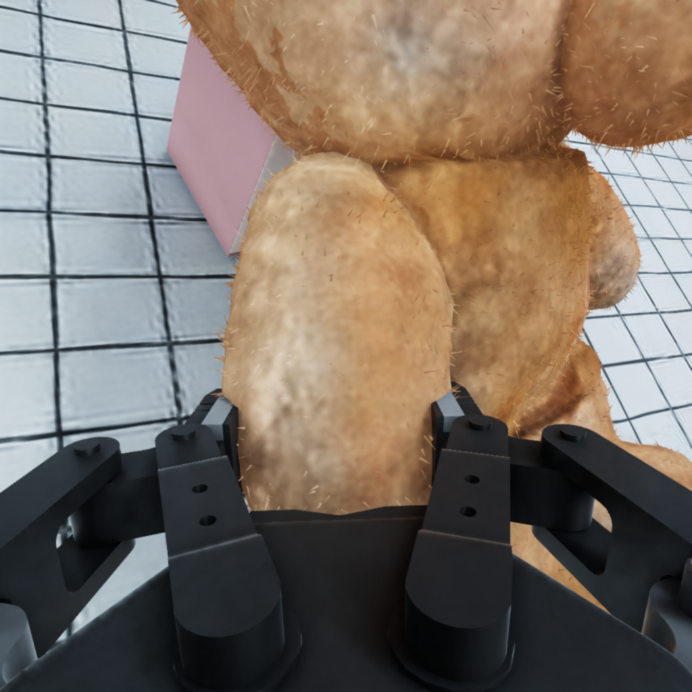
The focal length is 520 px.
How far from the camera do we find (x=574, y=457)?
0.334ft

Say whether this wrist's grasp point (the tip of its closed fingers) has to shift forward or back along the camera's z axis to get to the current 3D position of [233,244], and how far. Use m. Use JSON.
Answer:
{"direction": "forward", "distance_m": 0.122}

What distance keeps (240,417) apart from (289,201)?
2.25 inches

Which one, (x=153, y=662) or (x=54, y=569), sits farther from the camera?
(x=54, y=569)

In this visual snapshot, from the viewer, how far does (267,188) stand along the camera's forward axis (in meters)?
0.145

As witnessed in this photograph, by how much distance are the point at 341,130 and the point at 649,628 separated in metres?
0.130

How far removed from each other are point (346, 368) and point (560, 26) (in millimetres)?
103

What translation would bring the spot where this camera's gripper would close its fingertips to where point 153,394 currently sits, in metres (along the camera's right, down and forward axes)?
(-0.084, 0.004, 0.080)

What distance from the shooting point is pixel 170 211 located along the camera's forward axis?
0.942 ft

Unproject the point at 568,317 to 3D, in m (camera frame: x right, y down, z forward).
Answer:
(0.076, -0.010, 0.179)

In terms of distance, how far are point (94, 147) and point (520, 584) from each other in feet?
1.001

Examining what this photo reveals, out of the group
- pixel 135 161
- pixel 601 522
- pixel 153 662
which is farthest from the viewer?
pixel 135 161

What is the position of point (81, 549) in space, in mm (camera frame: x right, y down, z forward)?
(-54, 42, 108)

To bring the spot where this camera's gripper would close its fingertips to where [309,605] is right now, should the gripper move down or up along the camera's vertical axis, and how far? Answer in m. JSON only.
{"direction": "down", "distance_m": 0.017}

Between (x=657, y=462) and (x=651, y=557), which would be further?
(x=657, y=462)

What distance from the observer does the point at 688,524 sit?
0.082 m

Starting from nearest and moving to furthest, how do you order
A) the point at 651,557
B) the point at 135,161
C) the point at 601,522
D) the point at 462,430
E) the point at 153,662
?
1. the point at 153,662
2. the point at 651,557
3. the point at 462,430
4. the point at 601,522
5. the point at 135,161

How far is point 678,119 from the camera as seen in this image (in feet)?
0.434

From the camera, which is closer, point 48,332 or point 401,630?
point 401,630

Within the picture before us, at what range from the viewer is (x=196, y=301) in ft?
0.875

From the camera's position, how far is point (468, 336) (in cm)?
15.5

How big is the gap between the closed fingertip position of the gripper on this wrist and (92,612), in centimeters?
12.4

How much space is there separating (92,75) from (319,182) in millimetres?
254

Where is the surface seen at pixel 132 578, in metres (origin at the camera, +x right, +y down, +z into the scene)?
(-0.081, 0.089, 0.199)

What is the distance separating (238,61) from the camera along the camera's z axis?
0.482ft

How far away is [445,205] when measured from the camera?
0.147 m

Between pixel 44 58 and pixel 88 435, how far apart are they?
0.763 feet
